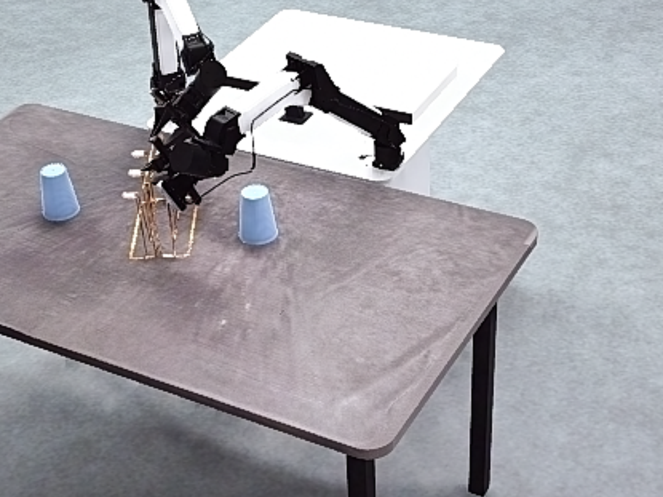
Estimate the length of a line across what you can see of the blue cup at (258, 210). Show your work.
Physical size ≈ 12.3 cm
Opposite edges: (258, 185), (258, 244)
Apparent size = 244 − 185 = 59 px
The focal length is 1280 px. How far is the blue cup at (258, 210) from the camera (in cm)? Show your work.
Distance from the camera = focal length × physical size ÷ apparent size = 1280 × 12.3 ÷ 59 = 266.8 cm
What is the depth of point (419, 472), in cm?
319.3
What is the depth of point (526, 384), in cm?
341.8
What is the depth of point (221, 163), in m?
2.528
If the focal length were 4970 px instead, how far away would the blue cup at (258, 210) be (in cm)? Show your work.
Distance from the camera = focal length × physical size ÷ apparent size = 4970 × 12.3 ÷ 59 = 1036.1 cm
